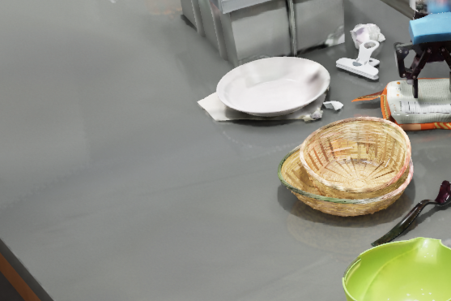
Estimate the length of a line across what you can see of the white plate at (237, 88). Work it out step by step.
Actual size: about 20.8 cm
Edges: (217, 93), (330, 79)
Size in pixels = sqrt((330 - 217)^2 + (93 - 79)^2) = 114 px
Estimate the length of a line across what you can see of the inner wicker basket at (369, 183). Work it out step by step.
Actual size: about 18.8 cm
Edges: (299, 158), (410, 158)
Size in pixels = 410 - 299 = 111 px
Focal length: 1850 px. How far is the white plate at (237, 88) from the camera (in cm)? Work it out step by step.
Depth = focal length * actual size / size in pixels = 1850 * 20.8 / 114 = 337.5 cm
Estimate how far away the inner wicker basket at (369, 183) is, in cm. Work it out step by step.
Depth = focal length * actual size / size in pixels = 1850 * 18.8 / 111 = 313.3 cm
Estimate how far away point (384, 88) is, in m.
3.332
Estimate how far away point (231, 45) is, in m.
3.512
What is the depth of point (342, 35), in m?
3.568
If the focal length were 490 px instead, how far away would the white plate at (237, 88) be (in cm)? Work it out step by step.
Depth = focal length * actual size / size in pixels = 490 * 20.8 / 114 = 89.4 cm
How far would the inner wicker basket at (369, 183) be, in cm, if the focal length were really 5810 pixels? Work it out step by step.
Depth = focal length * actual size / size in pixels = 5810 * 18.8 / 111 = 984.0 cm
